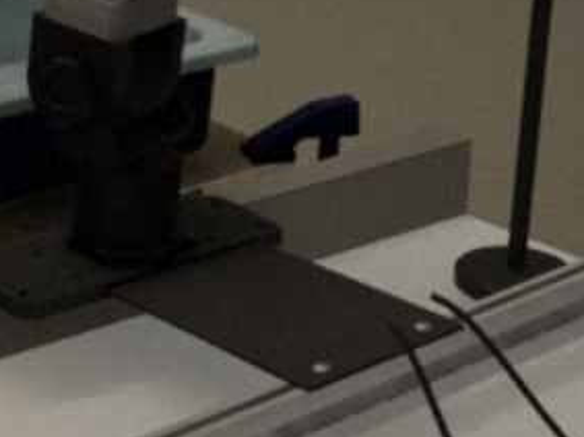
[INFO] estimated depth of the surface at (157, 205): 1.39 m.
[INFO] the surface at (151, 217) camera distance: 1.39 m.
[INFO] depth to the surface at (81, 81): 1.35 m.
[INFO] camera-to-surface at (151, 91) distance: 1.39 m.
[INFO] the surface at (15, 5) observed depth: 1.72 m.
